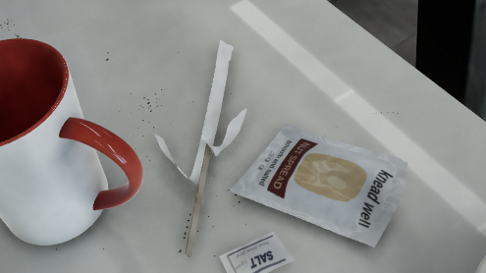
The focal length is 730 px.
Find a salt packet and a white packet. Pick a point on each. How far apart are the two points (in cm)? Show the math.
Salt packet: pixel (254, 251), depth: about 44.4 cm
White packet: pixel (293, 180), depth: about 46.2 cm
Gap in the image plane: about 5.1 cm
Depth gap = 46.2 - 44.4 = 1.8 cm
Straight-line distance = sqrt(gap in the image plane^2 + depth gap^2) = sqrt(5.1^2 + 1.8^2) = 5.4 cm
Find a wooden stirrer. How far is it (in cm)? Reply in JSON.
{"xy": [195, 220], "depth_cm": 46.4}
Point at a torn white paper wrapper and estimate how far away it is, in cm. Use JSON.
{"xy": [211, 128], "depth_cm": 49.8}
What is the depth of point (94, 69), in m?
0.58
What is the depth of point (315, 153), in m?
0.47
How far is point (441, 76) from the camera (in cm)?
100.7
